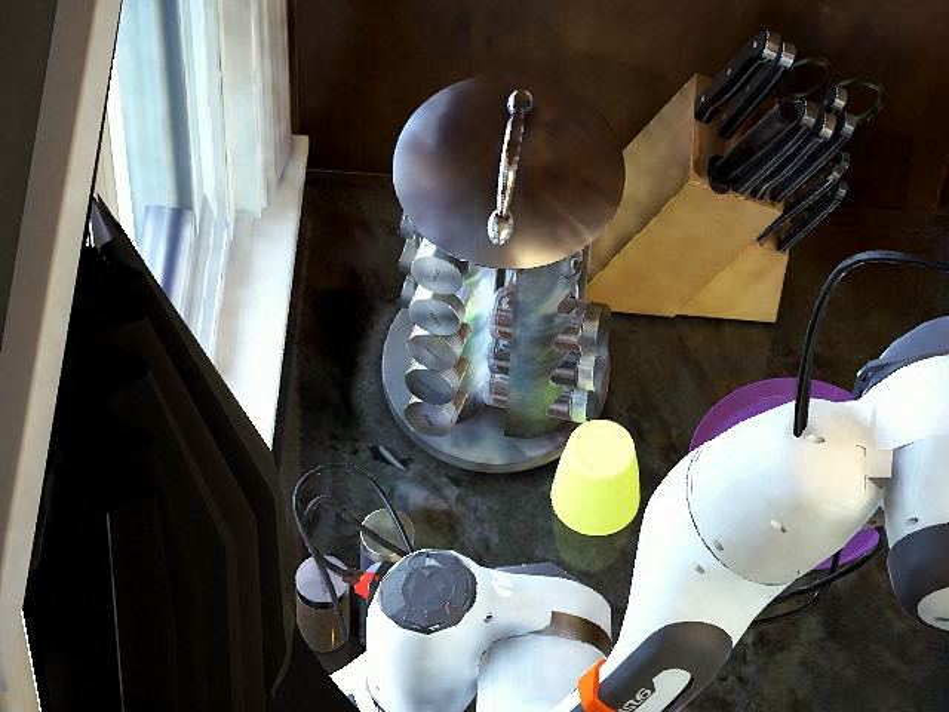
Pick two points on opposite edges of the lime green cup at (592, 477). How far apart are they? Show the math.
True size ≈ 7.1 cm
Edges: (554, 477), (639, 477)
Size in the image = 639 - 554 = 85 px
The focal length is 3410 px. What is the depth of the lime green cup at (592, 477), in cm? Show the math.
Depth = focal length · true size / size in the image = 3410 · 7.1 / 85 = 284.8 cm
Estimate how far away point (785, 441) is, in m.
2.222
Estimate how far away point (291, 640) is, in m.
2.205
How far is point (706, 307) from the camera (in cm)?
297.1
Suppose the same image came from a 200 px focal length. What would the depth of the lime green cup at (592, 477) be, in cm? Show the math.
Depth = focal length · true size / size in the image = 200 · 7.1 / 85 = 16.7 cm
